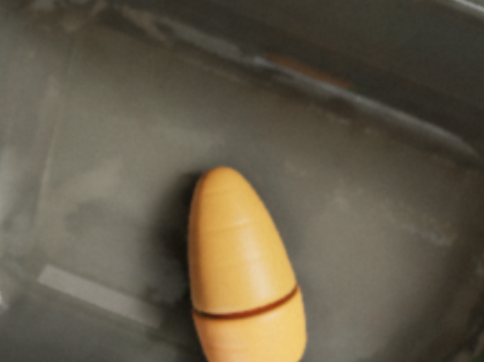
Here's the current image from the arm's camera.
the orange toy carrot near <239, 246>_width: 3.0 centimetres
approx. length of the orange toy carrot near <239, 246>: 4.5 centimetres
